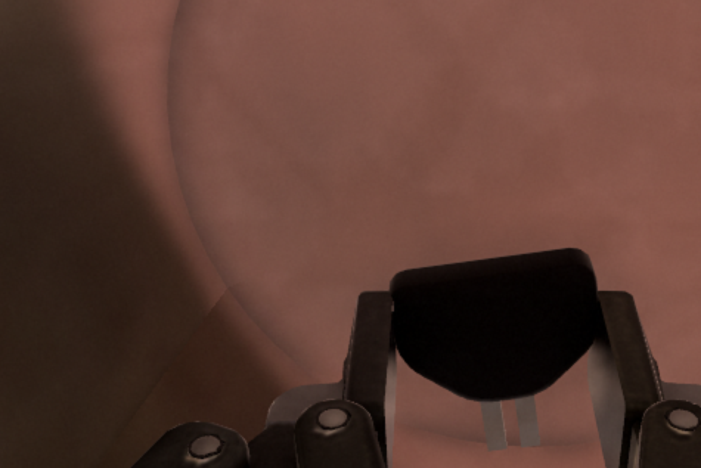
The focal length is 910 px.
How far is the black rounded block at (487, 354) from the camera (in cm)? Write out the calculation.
Real size ≈ 3.7 cm
Endpoints: (407, 365), (594, 340)
Apparent size = √((594 - 407)² + (365 - 340)²) = 189 px
Depth = focal length × real size / apparent size = 910 × 3.7 / 189 = 17.8 cm
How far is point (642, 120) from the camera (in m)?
0.20
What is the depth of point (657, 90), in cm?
19.5
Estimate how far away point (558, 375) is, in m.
0.18
